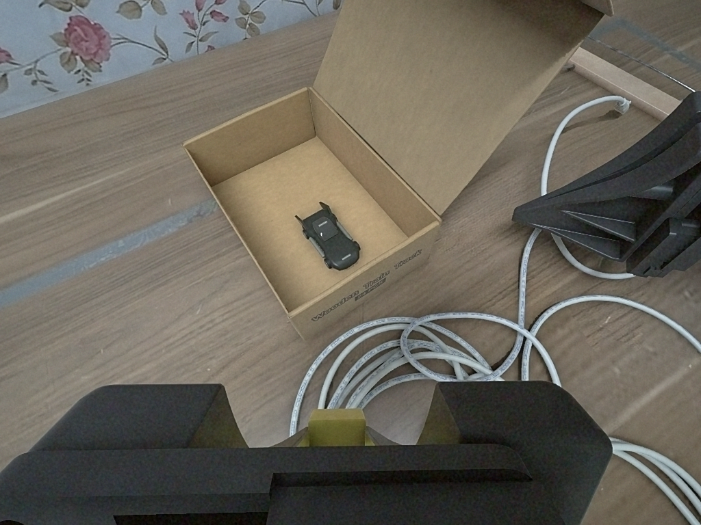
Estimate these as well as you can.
**Compare the depth of the black toy car at (324, 229) and the white ethernet cable at (393, 356). Which is farther?**
black toy car

**Pick the nearer of the spot at (570, 110) and the spot at (321, 406).**
spot at (321, 406)

**Tell me how far into the scene the spot at (626, 484) sits, measured from the camera. In cm, please. Just the number.**
22.6

**How long would a straight line from the white ethernet cable at (393, 356) to the black toy car at (324, 229) be? In cm, please. Just the number.**
13.0

**What's the distance between the spot at (321, 406) and the spot at (626, 484)? In cm, please. Just the number.**
22.5

**What depth would a depth sensor at the camera report for the spot at (657, 63)? In cm, please. Just the number.**
43.8

